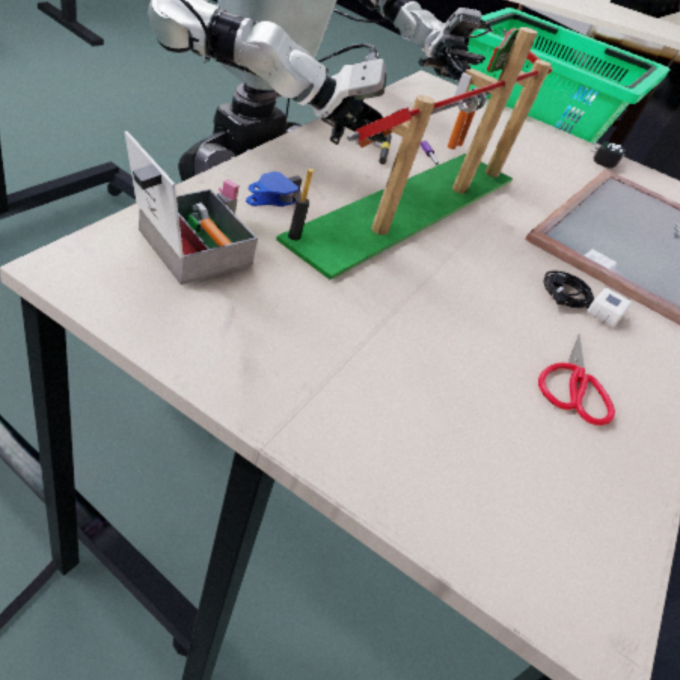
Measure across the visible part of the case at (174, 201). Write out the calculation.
Actual size ≈ 14.1 cm
Opposite edges: (138, 212), (238, 184)
Size in the image = sqrt((238 - 138)^2 + (212 - 184)^2) = 104 px
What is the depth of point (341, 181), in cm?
103.8
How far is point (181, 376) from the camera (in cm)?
65.5
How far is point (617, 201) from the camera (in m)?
1.123
